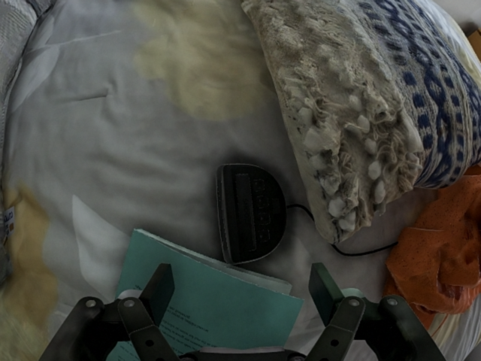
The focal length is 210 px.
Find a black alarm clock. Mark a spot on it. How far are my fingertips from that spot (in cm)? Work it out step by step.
Where the fingertips would meet: pixel (241, 267), depth: about 13.4 cm
Black alarm clock: pixel (244, 230), depth: about 18.2 cm
Ahead = object depth - fingertip depth = 18.2 - 13.4 = 4.8 cm
Right of the fingertips: about 0.3 cm
Down from the fingertips: about -1.4 cm
Straight-line distance = sqrt(ahead^2 + right^2 + down^2) = sqrt(4.8^2 + 0.3^2 + (-1.4)^2) = 5.0 cm
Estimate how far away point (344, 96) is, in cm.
14.7
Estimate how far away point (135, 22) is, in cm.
25.9
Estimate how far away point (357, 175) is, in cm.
14.7
